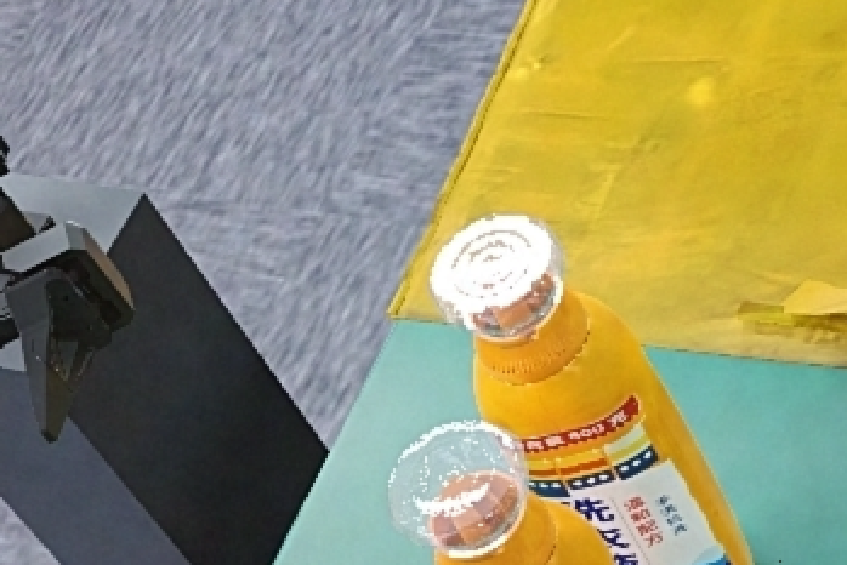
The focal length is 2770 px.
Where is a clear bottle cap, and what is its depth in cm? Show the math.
Pixel: (491, 260)
Opposite edges: (434, 259), (560, 291)
Size in the image = √((560 − 434)² + (291 − 259)²) = 130 px
Actual size ≈ 6.4 cm
Distance from the camera = focal length × actual size ÷ size in the image = 2770 × 6.4 ÷ 130 = 136.4 cm
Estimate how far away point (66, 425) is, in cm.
168.8
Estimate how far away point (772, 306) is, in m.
1.607
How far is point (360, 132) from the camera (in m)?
2.940
